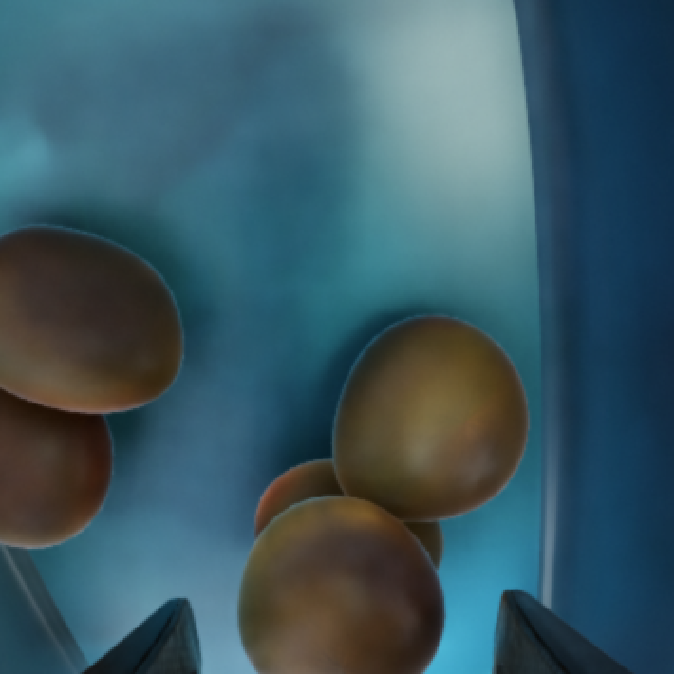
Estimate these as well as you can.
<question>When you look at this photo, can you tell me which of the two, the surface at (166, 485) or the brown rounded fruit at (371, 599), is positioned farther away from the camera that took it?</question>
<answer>The surface at (166, 485)</answer>
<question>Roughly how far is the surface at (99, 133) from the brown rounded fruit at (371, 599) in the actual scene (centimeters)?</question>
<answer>9.4 cm</answer>
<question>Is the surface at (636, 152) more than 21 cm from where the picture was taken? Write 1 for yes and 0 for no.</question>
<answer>0</answer>
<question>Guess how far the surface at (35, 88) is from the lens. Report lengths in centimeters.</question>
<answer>10.4 cm</answer>
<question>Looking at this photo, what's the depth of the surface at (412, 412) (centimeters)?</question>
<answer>10.0 cm</answer>
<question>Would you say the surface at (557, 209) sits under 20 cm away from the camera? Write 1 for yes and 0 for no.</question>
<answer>1</answer>
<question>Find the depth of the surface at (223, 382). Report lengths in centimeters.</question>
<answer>12.5 cm</answer>
